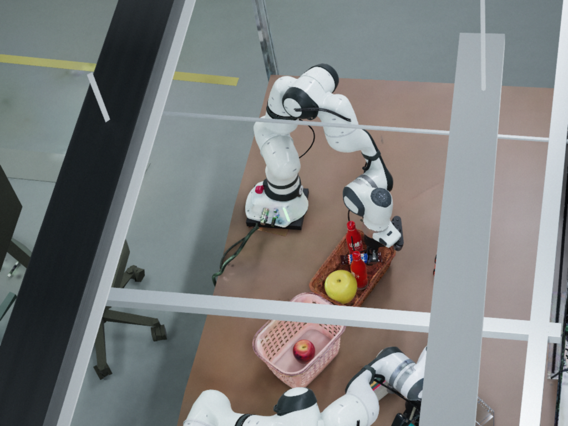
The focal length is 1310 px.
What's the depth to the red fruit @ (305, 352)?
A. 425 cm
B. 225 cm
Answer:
A
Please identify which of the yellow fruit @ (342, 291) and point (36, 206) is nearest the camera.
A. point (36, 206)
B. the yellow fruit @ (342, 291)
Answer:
B
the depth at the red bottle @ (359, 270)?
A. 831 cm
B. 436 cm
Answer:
B
